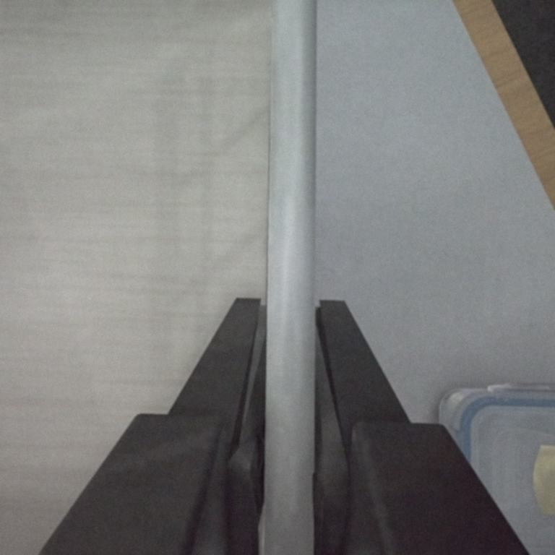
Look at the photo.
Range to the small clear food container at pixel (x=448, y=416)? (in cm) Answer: Roughly 25.9 cm.
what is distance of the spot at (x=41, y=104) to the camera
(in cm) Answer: That's 9.3 cm.
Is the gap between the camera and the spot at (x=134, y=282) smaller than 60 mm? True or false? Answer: false
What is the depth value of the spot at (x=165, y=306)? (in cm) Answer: The spot at (x=165, y=306) sits about 8.8 cm away.
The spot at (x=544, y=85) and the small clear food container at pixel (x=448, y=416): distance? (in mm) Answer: Around 949 mm.
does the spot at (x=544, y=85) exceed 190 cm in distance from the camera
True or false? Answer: false
